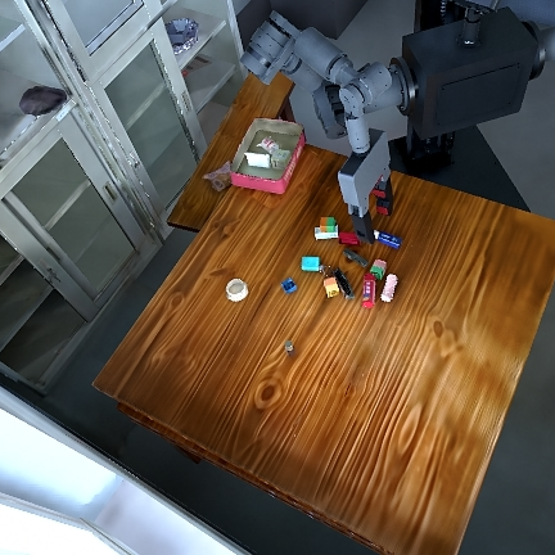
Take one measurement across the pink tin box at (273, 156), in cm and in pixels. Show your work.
Real span: about 20.1 cm
Edge pixels: (240, 143), (295, 166)
Span in pixels = sqrt((295 - 240)^2 + (166 - 143)^2) = 60 px
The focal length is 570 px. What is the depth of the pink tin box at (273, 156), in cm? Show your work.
Distance from the camera = focal length * real span / span in pixels = 570 * 20.1 / 60 = 190.9 cm
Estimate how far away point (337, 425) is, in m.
1.415
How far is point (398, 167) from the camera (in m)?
2.243
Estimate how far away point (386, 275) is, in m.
1.616
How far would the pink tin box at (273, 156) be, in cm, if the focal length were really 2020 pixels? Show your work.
Distance from the camera = focal length * real span / span in pixels = 2020 * 20.1 / 60 = 676.7 cm
